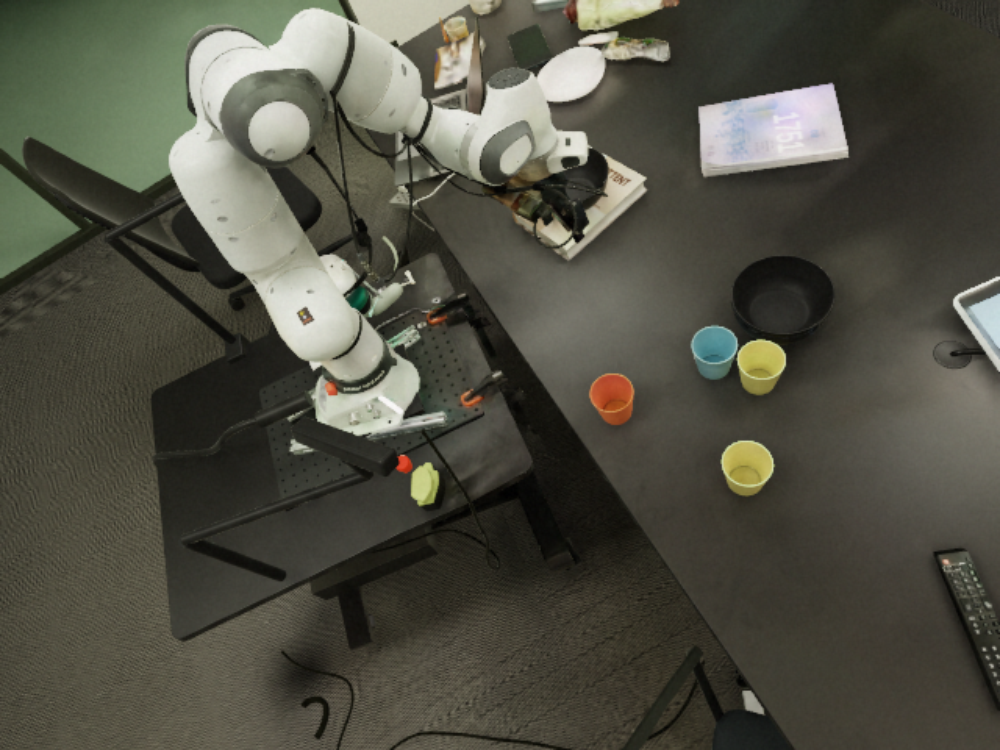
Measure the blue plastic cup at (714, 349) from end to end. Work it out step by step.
Physical span ≈ 9.5 cm
Edges: (714, 326), (714, 379)
Span in pixels = 379 − 326 = 53 px
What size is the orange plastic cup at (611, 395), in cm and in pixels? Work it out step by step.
Physical span ≈ 9.3 cm
Edges: (611, 373), (611, 424)
Span in pixels = 424 − 373 = 51 px
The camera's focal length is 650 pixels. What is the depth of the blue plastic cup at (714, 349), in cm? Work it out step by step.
Depth = focal length × physical span ÷ span in pixels = 650 × 9.5 ÷ 53 = 116.5 cm
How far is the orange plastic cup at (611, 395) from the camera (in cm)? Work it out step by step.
Depth = focal length × physical span ÷ span in pixels = 650 × 9.3 ÷ 51 = 118.5 cm
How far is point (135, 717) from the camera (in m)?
1.960
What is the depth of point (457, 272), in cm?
246.0
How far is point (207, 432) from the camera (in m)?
1.428
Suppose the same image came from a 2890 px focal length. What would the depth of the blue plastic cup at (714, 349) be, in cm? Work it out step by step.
Depth = focal length × physical span ÷ span in pixels = 2890 × 9.5 ÷ 53 = 518.0 cm
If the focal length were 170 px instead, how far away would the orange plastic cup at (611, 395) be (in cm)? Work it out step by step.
Depth = focal length × physical span ÷ span in pixels = 170 × 9.3 ÷ 51 = 31.0 cm
